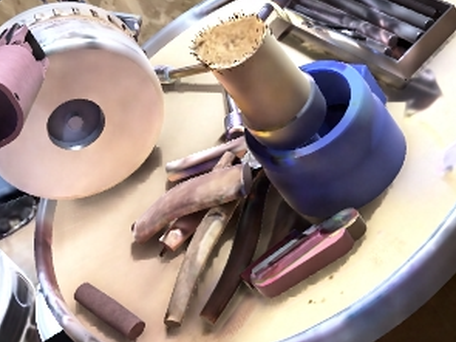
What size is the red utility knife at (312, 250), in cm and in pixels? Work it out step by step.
Real size ~ 8.3 cm
Edges: (255, 286), (363, 219)
Apparent size = sqrt((363 - 255)**2 + (286 - 219)**2) = 127 px
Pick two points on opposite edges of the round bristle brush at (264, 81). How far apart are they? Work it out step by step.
Real size ~ 4.7 cm
Edges: (234, 103), (293, 60)
Apparent size = sqrt((293 - 234)**2 + (103 - 60)**2) = 73 px
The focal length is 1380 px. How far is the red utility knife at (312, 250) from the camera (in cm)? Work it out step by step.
Distance = focal length * real size / apparent size = 1380 * 8.3 / 127 = 90.2 cm
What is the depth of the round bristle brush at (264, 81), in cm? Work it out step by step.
Distance = focal length * real size / apparent size = 1380 * 4.7 / 73 = 88.8 cm
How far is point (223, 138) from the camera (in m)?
1.06
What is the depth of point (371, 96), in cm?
91.6
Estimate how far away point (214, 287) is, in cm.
95.5
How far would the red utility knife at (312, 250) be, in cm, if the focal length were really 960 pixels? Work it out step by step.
Distance = focal length * real size / apparent size = 960 * 8.3 / 127 = 62.7 cm
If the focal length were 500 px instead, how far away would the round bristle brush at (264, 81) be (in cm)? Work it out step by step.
Distance = focal length * real size / apparent size = 500 * 4.7 / 73 = 32.2 cm
